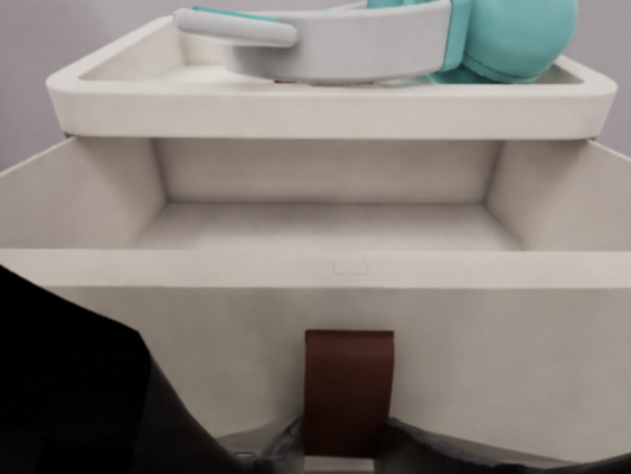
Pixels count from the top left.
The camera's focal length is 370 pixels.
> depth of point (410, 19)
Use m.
0.152 m or so.
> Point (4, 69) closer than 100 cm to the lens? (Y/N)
Y
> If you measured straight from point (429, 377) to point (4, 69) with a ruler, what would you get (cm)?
63.8 cm or so.
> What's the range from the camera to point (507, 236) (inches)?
It's 9.1 in away.
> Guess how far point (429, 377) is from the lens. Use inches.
Its depth is about 3.7 in.
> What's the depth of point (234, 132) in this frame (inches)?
Approximately 6.6 in.
